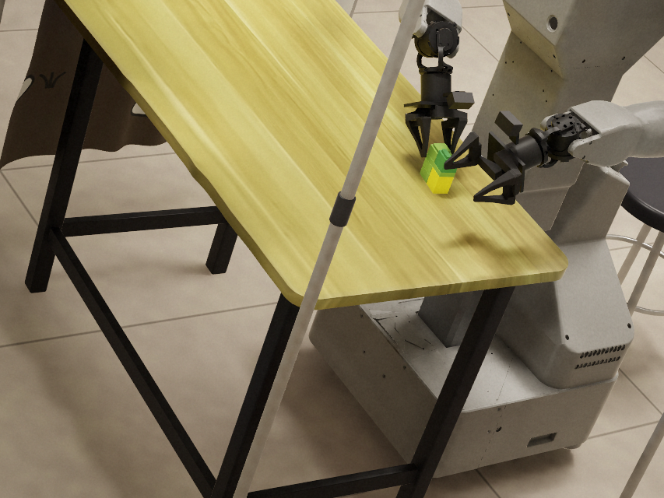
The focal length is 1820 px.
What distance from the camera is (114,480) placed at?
3610 mm

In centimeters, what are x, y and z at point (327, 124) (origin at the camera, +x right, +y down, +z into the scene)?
(-0.9, -23.7, 346.8)

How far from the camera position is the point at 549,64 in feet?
11.412

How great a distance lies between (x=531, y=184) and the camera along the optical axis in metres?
3.605

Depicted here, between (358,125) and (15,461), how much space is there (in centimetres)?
94.3

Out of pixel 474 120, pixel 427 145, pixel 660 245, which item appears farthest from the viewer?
pixel 474 120

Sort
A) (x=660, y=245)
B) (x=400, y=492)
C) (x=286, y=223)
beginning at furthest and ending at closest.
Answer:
(x=660, y=245) → (x=400, y=492) → (x=286, y=223)

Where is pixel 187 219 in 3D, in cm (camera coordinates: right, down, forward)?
(-32.6, -6.8, 411.2)

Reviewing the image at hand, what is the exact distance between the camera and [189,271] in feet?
13.912

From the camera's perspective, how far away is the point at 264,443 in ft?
9.948

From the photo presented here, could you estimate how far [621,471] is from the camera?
4106 millimetres

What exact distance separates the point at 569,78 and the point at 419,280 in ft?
1.901

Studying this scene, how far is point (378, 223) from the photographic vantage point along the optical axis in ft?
10.636

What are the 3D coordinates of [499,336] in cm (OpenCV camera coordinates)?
(36.3, 19.0, 395.4)

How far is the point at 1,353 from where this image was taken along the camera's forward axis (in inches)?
150.33

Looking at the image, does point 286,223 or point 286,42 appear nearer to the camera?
point 286,223

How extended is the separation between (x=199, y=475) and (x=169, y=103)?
703 mm

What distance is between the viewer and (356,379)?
3.932 meters

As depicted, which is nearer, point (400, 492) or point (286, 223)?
point (286, 223)

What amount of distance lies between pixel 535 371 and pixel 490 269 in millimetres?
699

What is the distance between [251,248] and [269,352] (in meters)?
0.192

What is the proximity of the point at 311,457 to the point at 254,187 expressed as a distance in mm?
831
